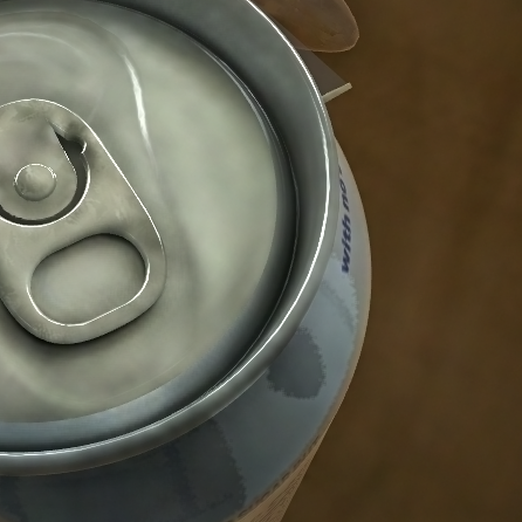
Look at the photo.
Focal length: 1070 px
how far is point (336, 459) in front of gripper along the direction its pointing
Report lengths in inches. Roughly 2.6 in ahead of the tips.
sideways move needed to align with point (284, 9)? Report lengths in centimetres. 3.1 cm to the right, roughly.
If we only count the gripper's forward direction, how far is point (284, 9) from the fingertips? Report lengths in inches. 3.5 in from the fingertips.
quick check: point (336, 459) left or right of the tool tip The answer is right.
